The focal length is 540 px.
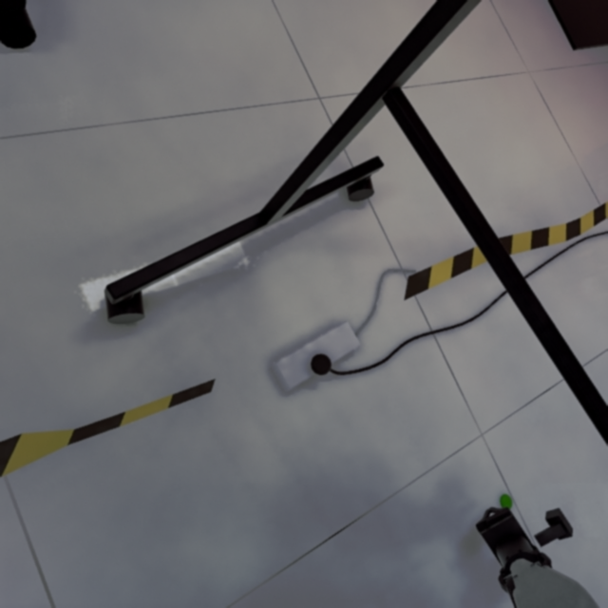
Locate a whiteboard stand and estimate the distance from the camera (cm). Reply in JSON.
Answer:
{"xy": [453, 14], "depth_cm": 52.8}

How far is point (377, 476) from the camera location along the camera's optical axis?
0.97 m

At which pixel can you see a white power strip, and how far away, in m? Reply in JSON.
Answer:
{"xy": [339, 338], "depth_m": 0.996}

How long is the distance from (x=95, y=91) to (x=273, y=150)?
1.123 ft

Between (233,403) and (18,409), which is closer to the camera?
(18,409)

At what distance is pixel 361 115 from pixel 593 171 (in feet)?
4.07

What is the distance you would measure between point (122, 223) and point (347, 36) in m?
0.77

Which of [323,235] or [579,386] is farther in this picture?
[323,235]

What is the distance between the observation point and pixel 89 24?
1.00m

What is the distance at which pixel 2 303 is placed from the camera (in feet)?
2.58

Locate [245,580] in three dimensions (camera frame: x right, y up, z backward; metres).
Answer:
(-0.088, -0.418, -0.818)

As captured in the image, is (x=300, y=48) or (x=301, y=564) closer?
(x=301, y=564)

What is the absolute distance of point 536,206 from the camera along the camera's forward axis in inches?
56.32

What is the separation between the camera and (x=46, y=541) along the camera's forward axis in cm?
72.1

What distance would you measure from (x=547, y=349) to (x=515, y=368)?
624 mm

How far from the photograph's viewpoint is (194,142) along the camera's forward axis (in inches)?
40.10

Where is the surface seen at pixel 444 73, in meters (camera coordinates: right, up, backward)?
(0.370, 0.609, -1.432)

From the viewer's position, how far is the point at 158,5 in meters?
1.08

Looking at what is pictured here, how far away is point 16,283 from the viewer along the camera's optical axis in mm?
804
